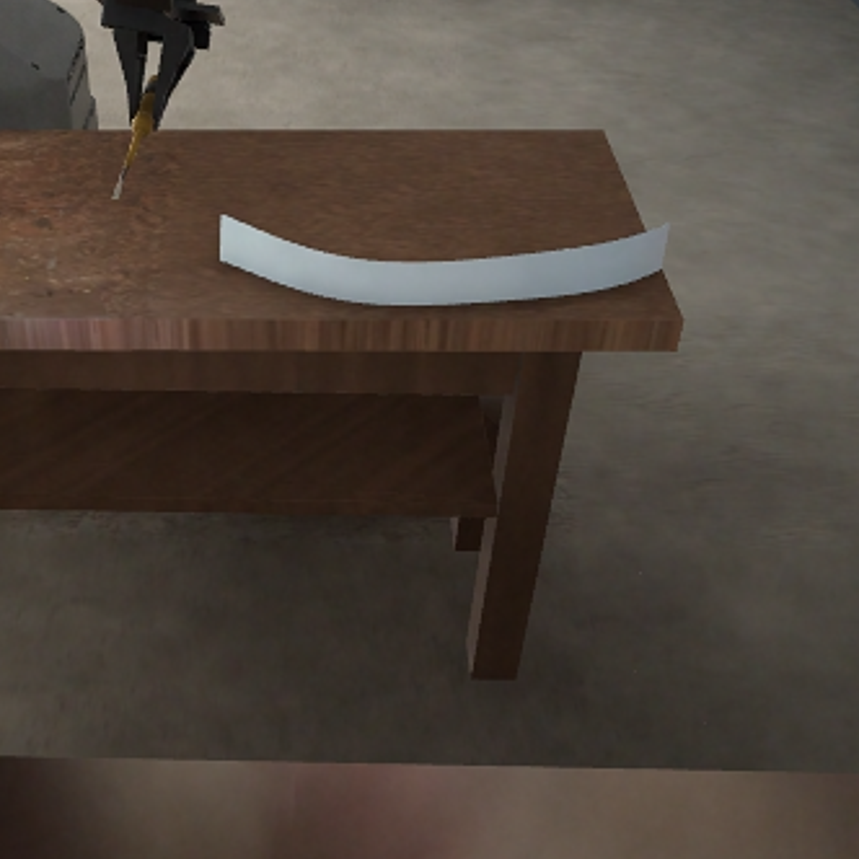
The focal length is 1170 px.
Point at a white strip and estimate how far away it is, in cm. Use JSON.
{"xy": [552, 283], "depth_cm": 88.0}
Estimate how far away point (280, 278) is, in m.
0.90
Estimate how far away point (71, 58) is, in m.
1.49
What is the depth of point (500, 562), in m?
1.04
